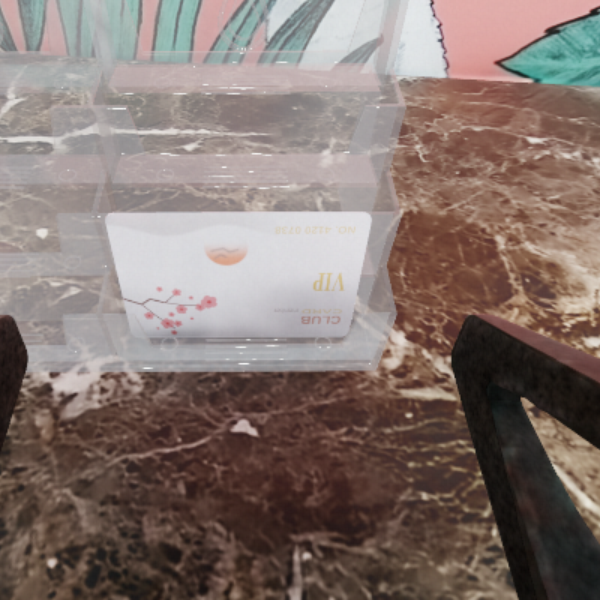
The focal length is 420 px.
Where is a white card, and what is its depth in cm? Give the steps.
Pixel: (224, 264)
Edge pixels: (117, 273), (361, 273)
Span in the image = 361 - 117 = 244 px
Actual span ≈ 8.6 cm
Depth = focal length · actual span / span in the image = 420 · 8.6 / 244 = 14.8 cm
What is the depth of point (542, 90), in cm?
27.6
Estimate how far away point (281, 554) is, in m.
0.13
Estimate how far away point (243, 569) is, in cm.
12.5
